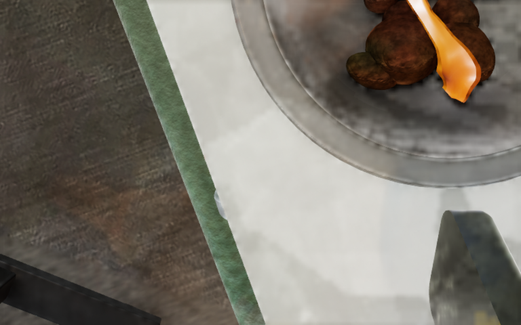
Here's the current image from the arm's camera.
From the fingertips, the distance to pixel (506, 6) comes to 218 millimetres.
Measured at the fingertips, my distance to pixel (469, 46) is 181 millimetres.
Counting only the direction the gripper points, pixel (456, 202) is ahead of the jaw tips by 90 millimetres.
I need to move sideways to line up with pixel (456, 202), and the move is 85 millimetres to the right.
